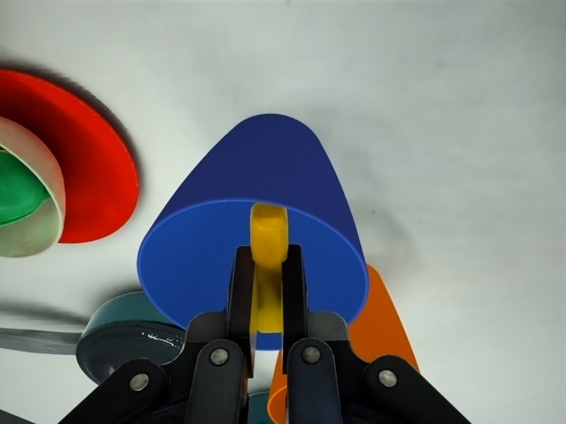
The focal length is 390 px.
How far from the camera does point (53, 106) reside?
0.178m

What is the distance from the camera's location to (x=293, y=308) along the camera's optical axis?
0.113 metres

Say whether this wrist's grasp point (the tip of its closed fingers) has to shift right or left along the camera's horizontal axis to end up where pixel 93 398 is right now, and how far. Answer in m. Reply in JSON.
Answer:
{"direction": "left", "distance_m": 0.039}

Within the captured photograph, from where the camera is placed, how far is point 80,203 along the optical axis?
0.218m

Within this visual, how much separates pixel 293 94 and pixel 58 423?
14.1cm

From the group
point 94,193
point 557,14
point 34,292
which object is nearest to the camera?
point 557,14

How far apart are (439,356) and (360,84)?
225 mm

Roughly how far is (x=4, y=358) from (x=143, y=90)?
312 mm

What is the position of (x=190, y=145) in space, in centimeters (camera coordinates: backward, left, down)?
(-19.3, 4.5, -3.2)

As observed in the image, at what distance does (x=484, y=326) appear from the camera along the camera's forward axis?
0.884 ft

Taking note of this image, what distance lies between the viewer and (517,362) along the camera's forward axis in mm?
295

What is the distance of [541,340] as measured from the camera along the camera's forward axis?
0.903ft

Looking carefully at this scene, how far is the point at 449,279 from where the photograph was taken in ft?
0.793

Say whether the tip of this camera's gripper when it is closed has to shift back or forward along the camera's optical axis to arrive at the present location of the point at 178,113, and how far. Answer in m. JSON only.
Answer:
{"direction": "forward", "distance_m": 0.041}

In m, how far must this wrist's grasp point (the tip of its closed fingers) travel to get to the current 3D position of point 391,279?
0.128

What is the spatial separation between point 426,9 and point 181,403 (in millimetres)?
154

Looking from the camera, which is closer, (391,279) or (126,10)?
(126,10)

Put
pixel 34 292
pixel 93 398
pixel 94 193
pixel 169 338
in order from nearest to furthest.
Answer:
1. pixel 93 398
2. pixel 94 193
3. pixel 169 338
4. pixel 34 292

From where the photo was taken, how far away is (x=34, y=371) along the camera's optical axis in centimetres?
36.1

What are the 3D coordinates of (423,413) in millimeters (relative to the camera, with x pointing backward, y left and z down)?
(-87, -31, 45)

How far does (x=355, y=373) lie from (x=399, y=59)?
0.122 metres

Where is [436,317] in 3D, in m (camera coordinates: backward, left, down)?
(-0.267, -0.104, 0.072)

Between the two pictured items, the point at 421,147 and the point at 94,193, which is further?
the point at 94,193

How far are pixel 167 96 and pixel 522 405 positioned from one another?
1.223 feet

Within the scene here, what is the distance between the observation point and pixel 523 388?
1.049ft

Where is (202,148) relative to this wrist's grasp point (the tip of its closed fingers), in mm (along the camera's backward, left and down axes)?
(-52, 35, -49)
